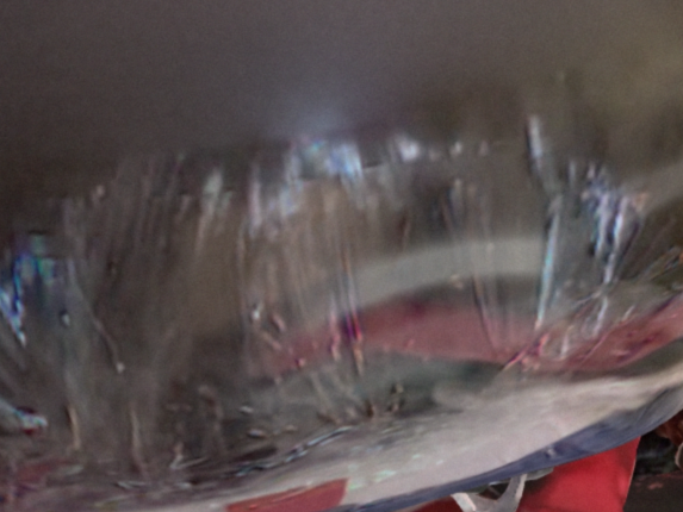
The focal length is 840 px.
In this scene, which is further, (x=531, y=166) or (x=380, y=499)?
(x=380, y=499)

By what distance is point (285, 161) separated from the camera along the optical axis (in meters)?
0.154

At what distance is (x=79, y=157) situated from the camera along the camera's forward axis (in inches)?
6.18

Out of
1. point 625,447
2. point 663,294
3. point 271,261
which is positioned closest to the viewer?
point 271,261

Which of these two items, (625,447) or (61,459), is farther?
(625,447)

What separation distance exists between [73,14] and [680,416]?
31.5cm

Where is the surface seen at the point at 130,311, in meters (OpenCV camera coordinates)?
(-0.039, 0.010, 0.156)

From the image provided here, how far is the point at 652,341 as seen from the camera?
7.66 inches

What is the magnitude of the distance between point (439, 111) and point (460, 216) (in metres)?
0.020

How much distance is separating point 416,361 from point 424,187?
0.116 feet

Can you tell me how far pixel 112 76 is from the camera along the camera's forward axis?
0.157 meters

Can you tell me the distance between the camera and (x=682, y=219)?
0.169m

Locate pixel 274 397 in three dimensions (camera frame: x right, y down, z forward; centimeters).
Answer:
(-1.3, 2.7, 16.1)

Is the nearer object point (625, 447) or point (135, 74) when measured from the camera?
point (135, 74)

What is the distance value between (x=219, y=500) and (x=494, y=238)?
0.264 ft

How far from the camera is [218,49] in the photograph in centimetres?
15.6

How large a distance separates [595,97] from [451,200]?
0.036 m

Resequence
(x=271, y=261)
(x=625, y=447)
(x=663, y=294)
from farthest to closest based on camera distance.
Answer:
(x=625, y=447) → (x=663, y=294) → (x=271, y=261)

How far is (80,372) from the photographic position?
0.523 feet

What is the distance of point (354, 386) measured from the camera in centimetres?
16.5

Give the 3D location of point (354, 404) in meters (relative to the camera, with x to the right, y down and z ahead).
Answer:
(0.003, 0.030, 0.169)

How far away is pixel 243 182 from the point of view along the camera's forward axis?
0.504ft

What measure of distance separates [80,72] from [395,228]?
66 mm
